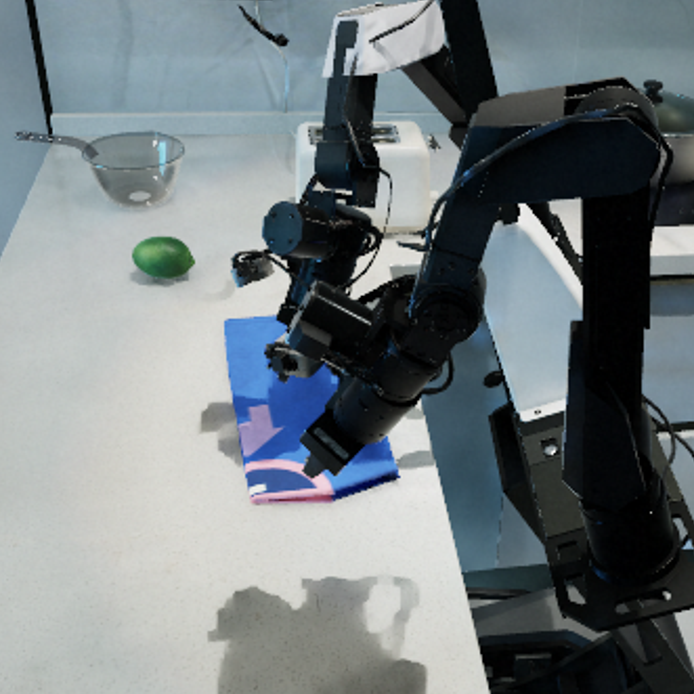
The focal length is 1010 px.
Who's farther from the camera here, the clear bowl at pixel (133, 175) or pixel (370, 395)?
The clear bowl at pixel (133, 175).
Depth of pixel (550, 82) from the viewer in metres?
About 2.10 m.
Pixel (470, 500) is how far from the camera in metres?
About 1.95 m.
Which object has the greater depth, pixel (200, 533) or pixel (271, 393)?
Pixel (271, 393).
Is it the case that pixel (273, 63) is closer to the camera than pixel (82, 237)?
No.
